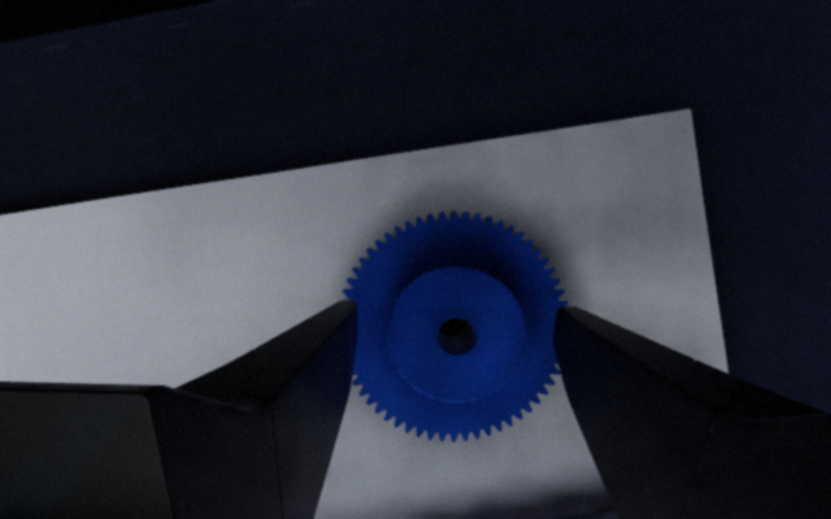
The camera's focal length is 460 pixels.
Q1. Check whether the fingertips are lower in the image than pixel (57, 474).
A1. no

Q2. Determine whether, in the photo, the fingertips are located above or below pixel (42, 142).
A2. below

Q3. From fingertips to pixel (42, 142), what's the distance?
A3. 13.5 centimeters

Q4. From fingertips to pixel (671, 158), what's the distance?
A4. 8.1 centimeters

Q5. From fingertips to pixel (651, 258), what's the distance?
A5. 6.4 centimeters

